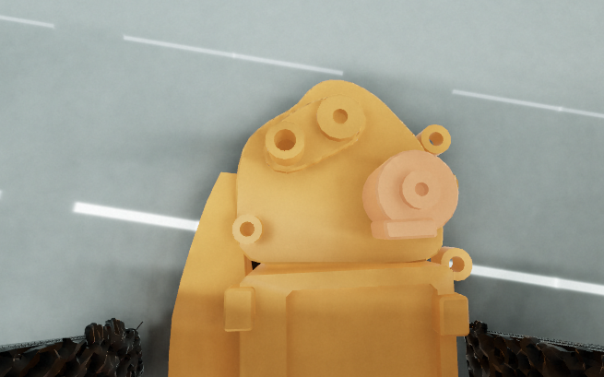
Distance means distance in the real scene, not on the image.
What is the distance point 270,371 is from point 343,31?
0.11 metres

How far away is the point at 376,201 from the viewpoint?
0.06 meters

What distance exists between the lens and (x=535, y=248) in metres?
0.09

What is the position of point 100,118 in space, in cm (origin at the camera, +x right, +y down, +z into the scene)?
(-6.7, -2.3, 9.8)

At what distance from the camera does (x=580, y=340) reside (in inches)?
3.51

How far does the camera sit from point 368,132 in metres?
0.08

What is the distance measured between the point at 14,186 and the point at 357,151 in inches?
4.25

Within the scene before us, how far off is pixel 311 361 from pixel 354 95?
6.7 centimetres

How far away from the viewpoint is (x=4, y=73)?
0.327 feet

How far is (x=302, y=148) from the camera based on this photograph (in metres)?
0.07

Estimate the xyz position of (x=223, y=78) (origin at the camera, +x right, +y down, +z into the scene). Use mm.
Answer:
(-27, -38, 100)

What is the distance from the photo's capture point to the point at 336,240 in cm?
7.4

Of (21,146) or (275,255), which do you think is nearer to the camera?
(275,255)

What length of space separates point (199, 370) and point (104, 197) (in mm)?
62

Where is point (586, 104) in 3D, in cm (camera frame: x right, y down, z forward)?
(10.1, -3.0, 10.0)

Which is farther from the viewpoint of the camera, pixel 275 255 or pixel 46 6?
pixel 46 6

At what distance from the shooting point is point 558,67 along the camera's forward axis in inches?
4.03

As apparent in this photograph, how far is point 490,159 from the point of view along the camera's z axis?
97mm

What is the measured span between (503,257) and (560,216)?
0.03 metres

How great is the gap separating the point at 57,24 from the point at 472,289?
0.544 ft
